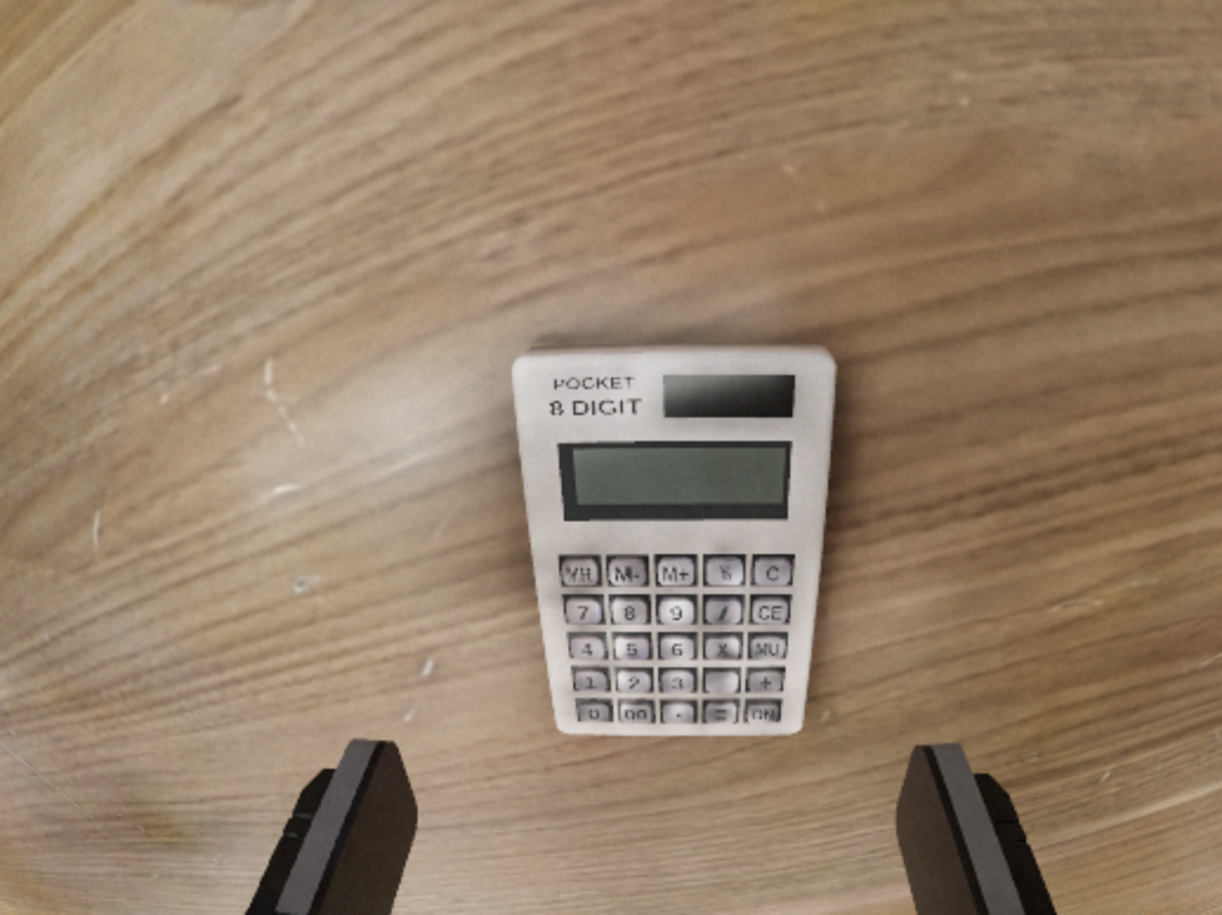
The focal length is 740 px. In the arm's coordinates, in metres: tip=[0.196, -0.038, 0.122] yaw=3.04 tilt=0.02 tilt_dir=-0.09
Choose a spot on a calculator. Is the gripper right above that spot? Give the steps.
Calculator: pixel (654, 541)
Spot straight below the gripper: (660, 652)
Offset right in the picture ≈ -0.001 m
Offset up in the picture ≈ 0.026 m
Picture right, in the arm's axes = (cos(yaw), sin(yaw)) = (cos(3.04), sin(3.04)) = (-0.995, 0.101)
Picture up, in the arm's axes = (-sin(yaw), cos(yaw)) = (-0.101, -0.995)
Move = offset right × picture right + offset up × picture up = -0.001 × (-0.995, 0.101) + 0.026 × (-0.101, -0.995) = (-0.002, -0.026) m
Goal = tip + move = (0.196, -0.038) + (-0.002, -0.026) = (0.194, -0.064) m
Distance to move = √((-0.002)² + (-0.026)²) = 0.026 m
Lined up (within 0.02 m)? 0.026 ≥ 0.02, so no
